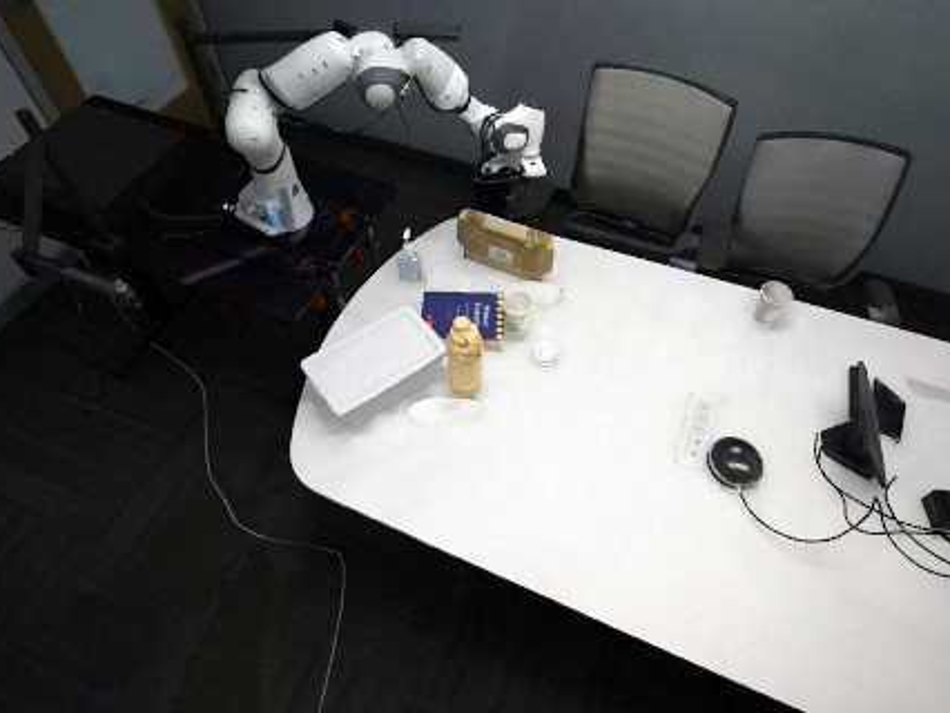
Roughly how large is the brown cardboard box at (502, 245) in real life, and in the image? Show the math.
Actual span ≈ 31.1 cm
Opposite edges: (457, 230), (552, 262)
Span in the image = √((552 - 457)² + (262 - 230)²) = 100 px
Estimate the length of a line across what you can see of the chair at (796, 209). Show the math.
Actual span ≈ 52.7 cm
Opposite edges: (742, 182), (872, 247)
Span in the image = √((872 - 742)² + (247 - 182)²) = 145 px
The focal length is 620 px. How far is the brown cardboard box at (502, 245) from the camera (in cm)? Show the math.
Depth = focal length · actual span / span in the image = 620 · 31.1 / 100 = 192.8 cm
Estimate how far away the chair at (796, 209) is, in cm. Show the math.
Depth = focal length · actual span / span in the image = 620 · 52.7 / 145 = 225.3 cm
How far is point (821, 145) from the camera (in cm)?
207.6
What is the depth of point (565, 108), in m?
2.845
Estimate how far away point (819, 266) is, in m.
2.331
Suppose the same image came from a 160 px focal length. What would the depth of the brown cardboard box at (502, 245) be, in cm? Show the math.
Depth = focal length · actual span / span in the image = 160 · 31.1 / 100 = 49.8 cm
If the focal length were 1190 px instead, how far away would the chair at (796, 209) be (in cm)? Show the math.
Depth = focal length · actual span / span in the image = 1190 · 52.7 / 145 = 432.5 cm
